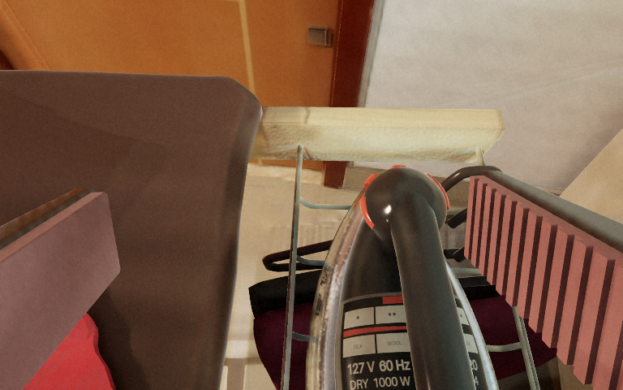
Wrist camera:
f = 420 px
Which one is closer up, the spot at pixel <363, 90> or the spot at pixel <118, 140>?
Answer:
The spot at pixel <118, 140>
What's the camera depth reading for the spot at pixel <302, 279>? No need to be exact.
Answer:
0.42 meters
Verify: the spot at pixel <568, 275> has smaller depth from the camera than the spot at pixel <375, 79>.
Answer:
Yes
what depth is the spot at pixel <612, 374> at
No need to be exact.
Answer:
0.05 meters
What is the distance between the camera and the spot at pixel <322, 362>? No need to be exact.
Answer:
0.26 meters
